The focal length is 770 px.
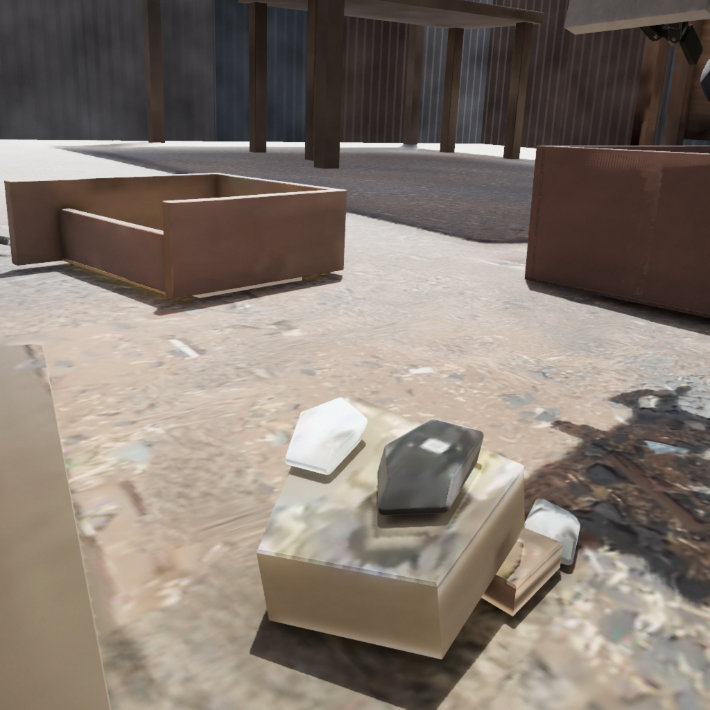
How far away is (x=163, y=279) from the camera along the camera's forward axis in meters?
1.029

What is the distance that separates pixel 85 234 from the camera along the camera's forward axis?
1154 mm

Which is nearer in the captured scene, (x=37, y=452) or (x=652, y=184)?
(x=37, y=452)

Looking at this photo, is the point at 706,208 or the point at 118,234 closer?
the point at 706,208

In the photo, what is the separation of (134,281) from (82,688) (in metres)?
0.816

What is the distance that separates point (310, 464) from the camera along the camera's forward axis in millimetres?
440

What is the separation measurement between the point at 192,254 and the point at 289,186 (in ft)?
1.004

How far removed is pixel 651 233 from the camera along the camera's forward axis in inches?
42.55

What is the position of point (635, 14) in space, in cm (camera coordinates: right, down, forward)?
(23.8, -28.9, 65.1)

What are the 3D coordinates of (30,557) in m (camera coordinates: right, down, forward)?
(-0.179, 0.111, 0.422)

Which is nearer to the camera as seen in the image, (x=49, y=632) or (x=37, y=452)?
(x=49, y=632)

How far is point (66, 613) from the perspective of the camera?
0.377m

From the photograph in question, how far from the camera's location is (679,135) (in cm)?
219.0

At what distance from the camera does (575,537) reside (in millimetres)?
469

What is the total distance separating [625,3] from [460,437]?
1.488 feet

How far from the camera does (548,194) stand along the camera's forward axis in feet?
3.936

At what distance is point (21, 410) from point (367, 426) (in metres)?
0.305
